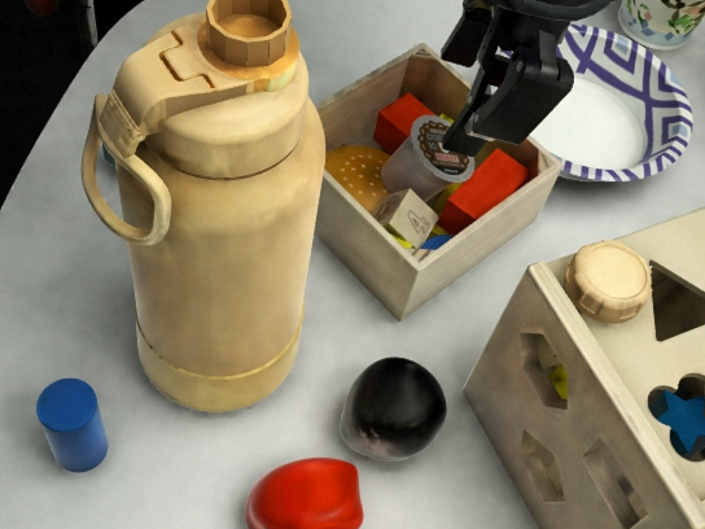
How much more remote from the camera is the surface at (699, 416) than the beige bottle seen at (242, 292) (inches)? Roughly is fine. Answer: 4 inches
Depth-wise, the bottle cap seen at (613, 285) or the wooden number cube seen at (393, 208): which comes first? Answer: The bottle cap
Tell me the distance between the camera and the red rounded toy seen at (314, 517). Use inches. Roughly is fine. Answer: 18 inches
Quick one: the blue cylinder block seen at (58, 412) nearer the lens than the surface at (349, 256)? Reply YES or NO. Answer: YES
Can you tell how far the surface at (459, 332) is from the camera (inches)? Roughly is fine. Answer: 23 inches
What depth would a depth sensor at the camera report for the surface at (524, 368) (inches)? Roughly is fine. Answer: 19 inches
the surface at (433, 180) further than 13 inches from cam
Reply YES or NO. Answer: YES
what's the real distance the wooden number cube seen at (393, 208) to the beige bottle seen at (242, 292)
Use inches. Roughly is fine. Answer: 7 inches
